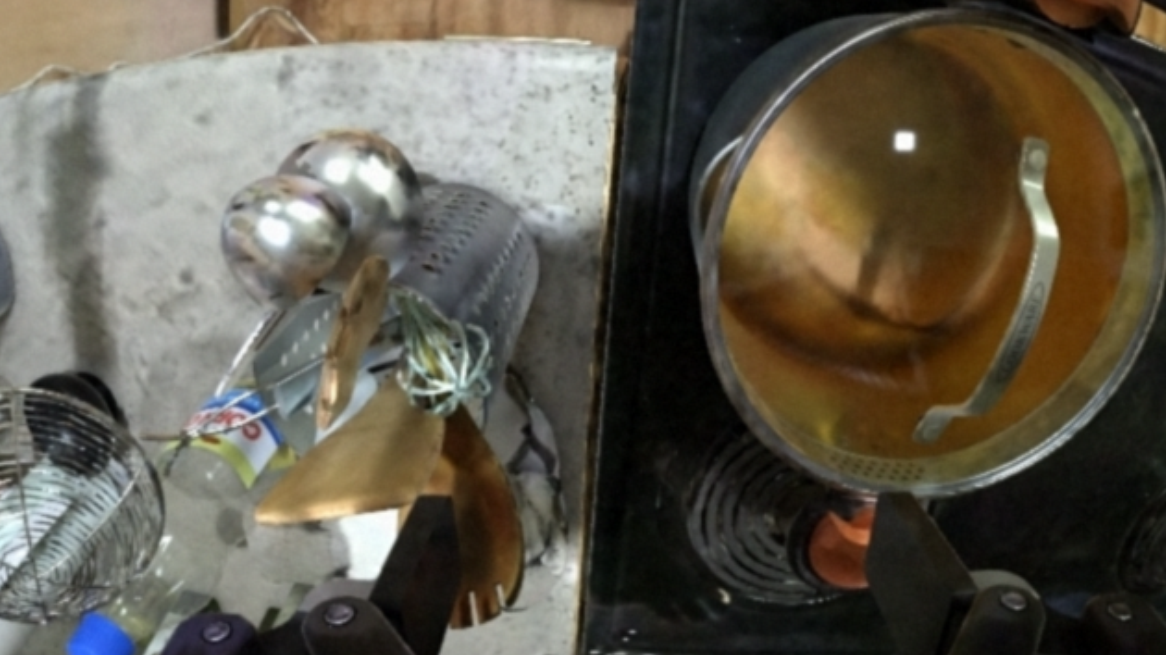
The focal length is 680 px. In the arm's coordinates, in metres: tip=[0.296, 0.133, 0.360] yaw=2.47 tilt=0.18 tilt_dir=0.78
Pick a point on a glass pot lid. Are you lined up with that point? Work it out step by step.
Glass pot lid: pixel (905, 271)
Spot straight below the gripper: (647, 196)
Error right in the image ≈ 0.095 m
Error up in the image ≈ 0.014 m, after correcting for the viewing angle (in raw pixels, the point is below the landing spot)
Image right, in the arm's axes = (cos(yaw), sin(yaw)) = (cos(2.47), sin(2.47)) = (-0.783, 0.622)
Image up, in the arm's axes = (-sin(yaw), cos(yaw)) = (-0.622, -0.783)
Move = error right · image right + error up · image up = 0.095 · (-0.783, 0.622) + 0.014 · (-0.622, -0.783) = (-0.083, 0.048) m
New position = tip + move = (0.296, 0.133) + (-0.083, 0.048) = (0.213, 0.181) m
Distance to move = √((-0.083)² + 0.048²) = 0.096 m
Lined up (within 0.02 m)? 0.096 ≥ 0.02, so no
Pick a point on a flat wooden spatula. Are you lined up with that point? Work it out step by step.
Flat wooden spatula: pixel (374, 448)
Spot straight below the gripper: (647, 196)
Error right in the image ≈ -0.102 m
Error up in the image ≈ -0.045 m
Image right, in the arm's axes = (cos(yaw), sin(yaw)) = (cos(2.47), sin(2.47)) = (-0.783, 0.622)
Image up, in the arm's axes = (-sin(yaw), cos(yaw)) = (-0.622, -0.783)
Move = error right · image right + error up · image up = -0.102 · (-0.783, 0.622) + (-0.045) · (-0.622, -0.783) = (0.108, -0.028) m
New position = tip + move = (0.296, 0.133) + (0.108, -0.028) = (0.404, 0.105) m
Distance to move = √(0.108² + (-0.028)²) = 0.112 m
Lined up (within 0.02 m)? 0.112 ≥ 0.02, so no
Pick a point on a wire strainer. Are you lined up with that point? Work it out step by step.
Wire strainer: pixel (65, 613)
Spot straight below the gripper: (647, 196)
Error right in the image ≈ -0.289 m
Error up in the image ≈ -0.129 m
Image right, in the arm's axes = (cos(yaw), sin(yaw)) = (cos(2.47), sin(2.47)) = (-0.783, 0.622)
Image up, in the arm's axes = (-sin(yaw), cos(yaw)) = (-0.622, -0.783)
Move = error right · image right + error up · image up = -0.289 · (-0.783, 0.622) + (-0.129) · (-0.622, -0.783) = (0.307, -0.079) m
New position = tip + move = (0.296, 0.133) + (0.307, -0.079) = (0.603, 0.054) m
Distance to move = √(0.307² + (-0.079)²) = 0.317 m
Lined up (within 0.02 m)? 0.317 ≥ 0.02, so no
